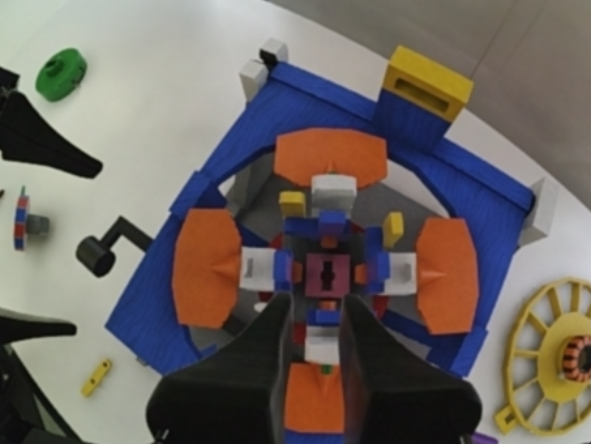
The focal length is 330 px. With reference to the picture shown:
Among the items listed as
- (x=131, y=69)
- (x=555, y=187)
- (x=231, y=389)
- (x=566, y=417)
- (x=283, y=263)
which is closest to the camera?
(x=231, y=389)

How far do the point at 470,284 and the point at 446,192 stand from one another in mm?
72

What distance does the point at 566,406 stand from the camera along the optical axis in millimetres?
309

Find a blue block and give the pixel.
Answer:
[378, 268]

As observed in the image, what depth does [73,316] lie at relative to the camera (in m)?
0.374

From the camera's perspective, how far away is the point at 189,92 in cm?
45.8

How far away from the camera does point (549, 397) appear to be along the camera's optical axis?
30.5 cm

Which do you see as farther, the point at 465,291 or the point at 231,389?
the point at 465,291

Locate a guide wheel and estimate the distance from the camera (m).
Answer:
(566,380), 0.303 m

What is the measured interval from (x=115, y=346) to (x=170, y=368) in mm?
221

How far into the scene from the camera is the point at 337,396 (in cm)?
18.0

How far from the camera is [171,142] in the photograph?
43.5 cm

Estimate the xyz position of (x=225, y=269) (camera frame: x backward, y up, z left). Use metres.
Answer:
(-0.200, -0.029, 0.043)

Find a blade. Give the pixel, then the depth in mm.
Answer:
(201, 242), 209 mm

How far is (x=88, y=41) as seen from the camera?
514mm

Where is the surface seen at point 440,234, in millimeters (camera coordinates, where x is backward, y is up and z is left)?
(-205, -9, -95)

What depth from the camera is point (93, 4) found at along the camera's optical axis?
21.75 inches

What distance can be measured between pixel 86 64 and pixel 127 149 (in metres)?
0.242

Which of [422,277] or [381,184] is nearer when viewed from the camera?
[422,277]

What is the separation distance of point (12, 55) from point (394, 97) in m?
0.894
